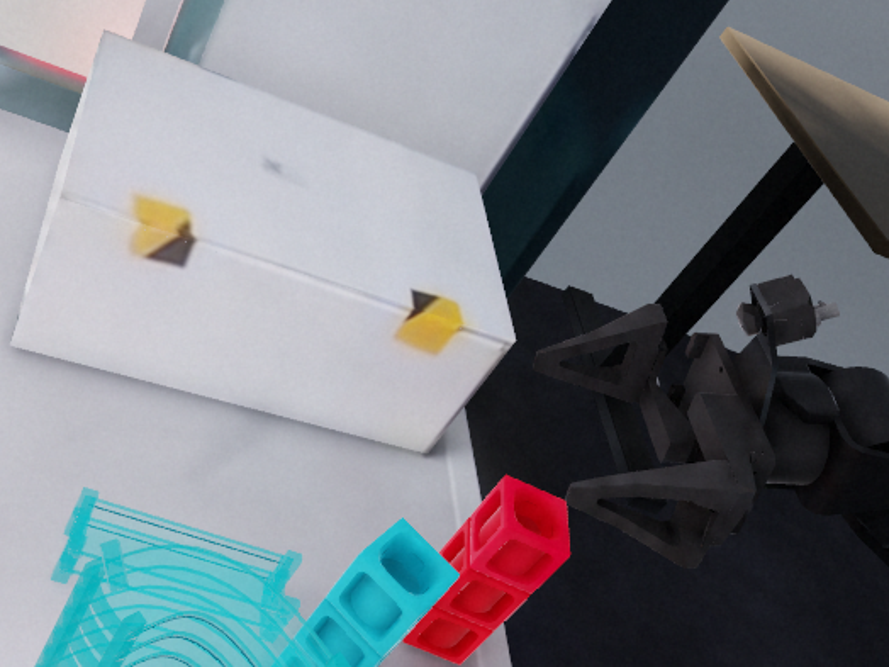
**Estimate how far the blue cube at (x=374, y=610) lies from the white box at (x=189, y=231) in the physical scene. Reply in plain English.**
It's about 10.5 in.

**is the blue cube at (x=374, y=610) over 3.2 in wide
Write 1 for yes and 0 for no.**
0

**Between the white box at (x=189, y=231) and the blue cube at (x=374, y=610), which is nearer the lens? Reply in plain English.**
The blue cube.

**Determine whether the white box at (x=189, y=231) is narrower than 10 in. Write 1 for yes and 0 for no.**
0

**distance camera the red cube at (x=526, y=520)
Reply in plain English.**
Roughly 24.9 in from the viewpoint.

